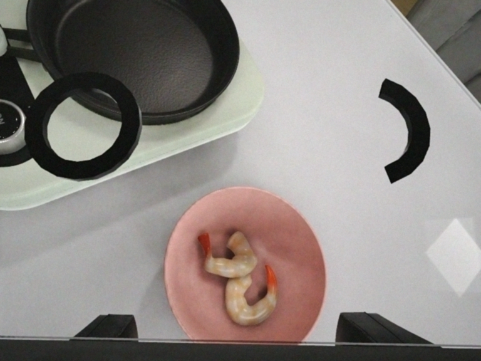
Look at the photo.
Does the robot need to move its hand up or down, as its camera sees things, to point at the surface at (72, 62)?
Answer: Up
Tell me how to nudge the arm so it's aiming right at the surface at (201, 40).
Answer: Left by 3.5 cm, then up by 16.4 cm
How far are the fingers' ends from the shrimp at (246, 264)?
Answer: Around 16.5 cm
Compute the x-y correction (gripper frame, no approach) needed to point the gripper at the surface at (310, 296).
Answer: Right by 6.0 cm, then down by 5.6 cm
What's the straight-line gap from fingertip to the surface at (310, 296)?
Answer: Around 17.3 cm
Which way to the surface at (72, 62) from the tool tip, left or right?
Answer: Left
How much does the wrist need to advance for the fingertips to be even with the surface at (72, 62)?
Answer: Around 17.2 cm
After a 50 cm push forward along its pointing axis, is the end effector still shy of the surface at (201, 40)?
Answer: No
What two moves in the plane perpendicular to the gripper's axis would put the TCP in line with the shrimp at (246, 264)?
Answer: Right by 0.7 cm, then down by 3.2 cm
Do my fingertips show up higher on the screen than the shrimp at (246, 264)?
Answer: No
